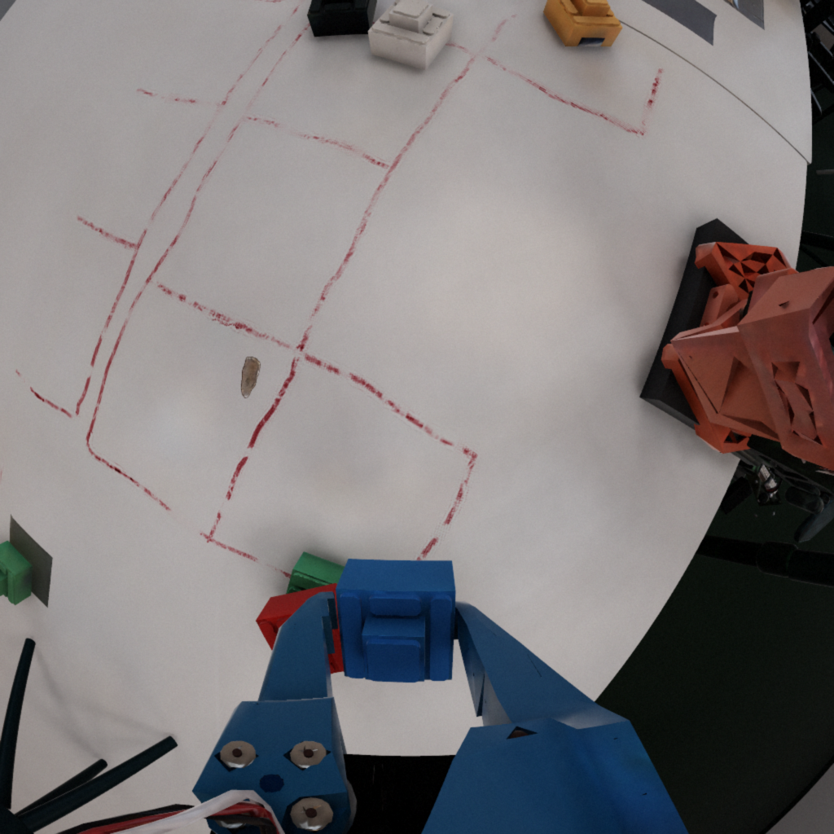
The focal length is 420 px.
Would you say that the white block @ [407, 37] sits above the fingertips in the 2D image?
yes
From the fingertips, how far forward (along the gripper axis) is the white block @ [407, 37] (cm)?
5.4
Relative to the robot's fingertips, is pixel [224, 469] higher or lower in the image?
higher
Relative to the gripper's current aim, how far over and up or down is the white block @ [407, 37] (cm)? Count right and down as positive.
(+0.1, -23.4)
